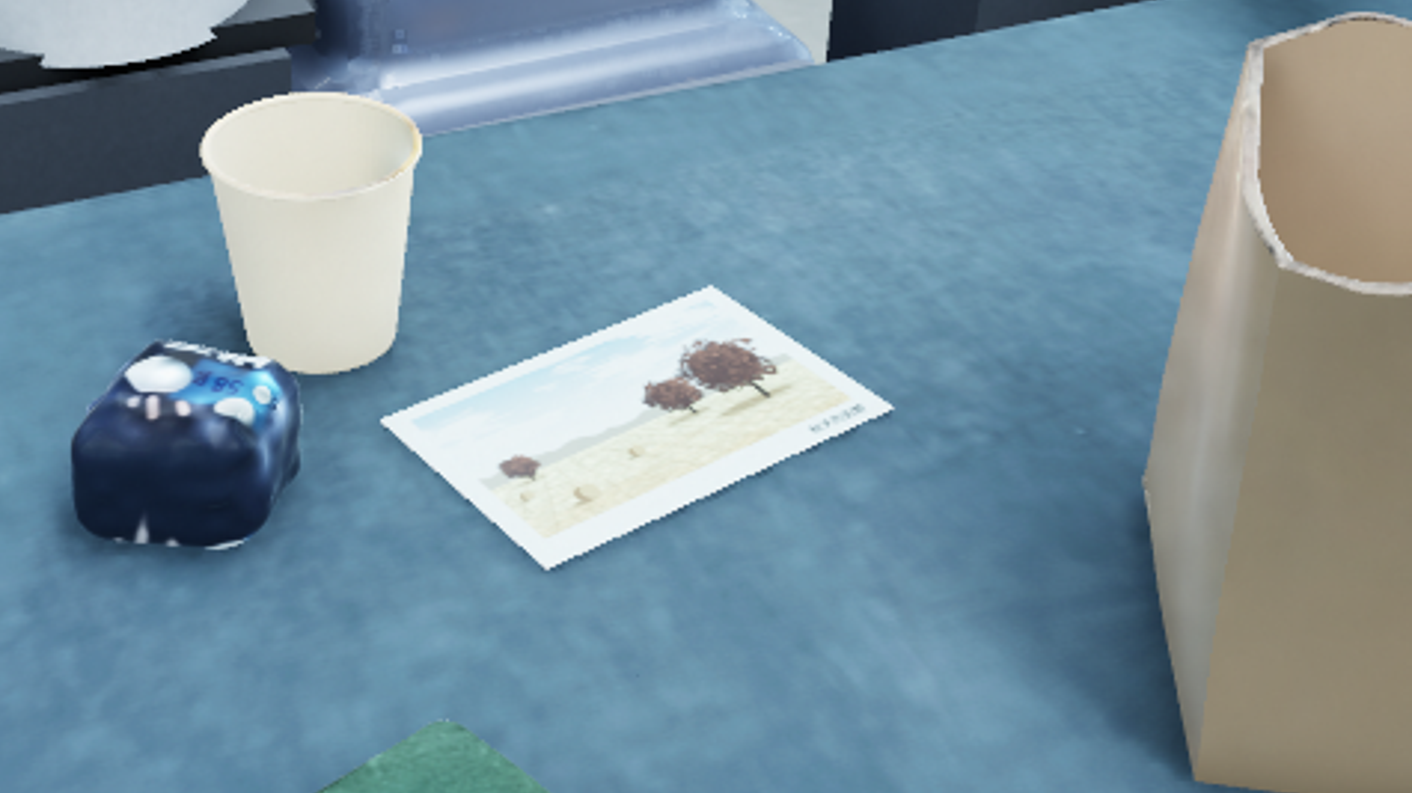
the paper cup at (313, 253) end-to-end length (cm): 10
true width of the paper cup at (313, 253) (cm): 6
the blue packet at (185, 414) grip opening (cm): 7
